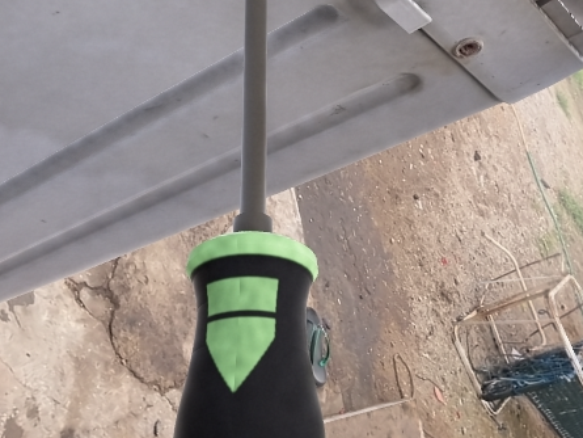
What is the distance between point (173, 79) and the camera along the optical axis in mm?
376

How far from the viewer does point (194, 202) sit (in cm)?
49.9

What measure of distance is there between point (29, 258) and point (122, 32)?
29.5 cm

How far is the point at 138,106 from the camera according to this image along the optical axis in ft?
1.346

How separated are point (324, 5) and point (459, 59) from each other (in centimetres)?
7.3

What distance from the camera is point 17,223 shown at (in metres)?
0.522

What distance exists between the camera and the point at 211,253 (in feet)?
0.538

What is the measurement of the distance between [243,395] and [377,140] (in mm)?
302

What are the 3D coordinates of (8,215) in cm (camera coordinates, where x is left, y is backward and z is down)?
(18.8, -51.0, -0.2)

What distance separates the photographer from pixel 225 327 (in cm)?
15.7

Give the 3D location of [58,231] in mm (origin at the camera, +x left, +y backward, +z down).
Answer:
(162, -535, 9)

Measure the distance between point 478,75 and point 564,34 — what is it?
1.66 inches

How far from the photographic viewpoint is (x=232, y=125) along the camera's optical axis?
416 millimetres

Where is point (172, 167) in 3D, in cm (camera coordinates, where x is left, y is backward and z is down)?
(7.1, -45.6, -3.1)

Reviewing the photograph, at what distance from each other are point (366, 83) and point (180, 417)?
25.9 centimetres

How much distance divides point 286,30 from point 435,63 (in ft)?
0.240

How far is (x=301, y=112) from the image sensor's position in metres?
0.405

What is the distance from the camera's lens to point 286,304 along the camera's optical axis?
162 millimetres
